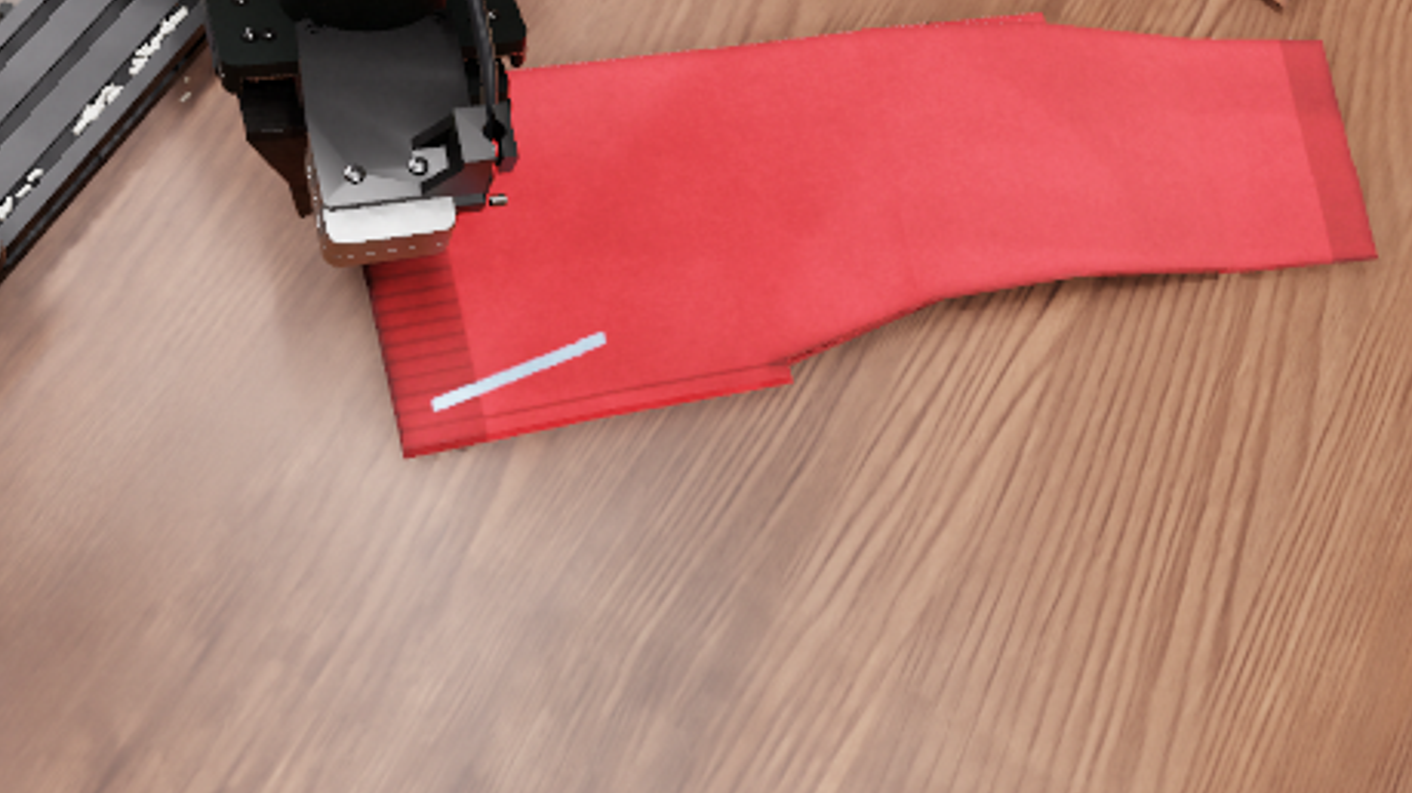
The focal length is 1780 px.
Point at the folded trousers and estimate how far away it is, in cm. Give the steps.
Position in the image: (847, 210)
Opposite edges: (366, 283), (1334, 91)
Size in pixels = √((1334 - 366)² + (283 - 91)²) = 987 px
True size ≈ 45.6 cm
Depth = focal length × true size / size in pixels = 1780 × 45.6 / 987 = 82.2 cm
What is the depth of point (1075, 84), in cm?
81.1
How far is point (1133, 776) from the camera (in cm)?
70.8
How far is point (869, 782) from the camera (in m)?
0.681
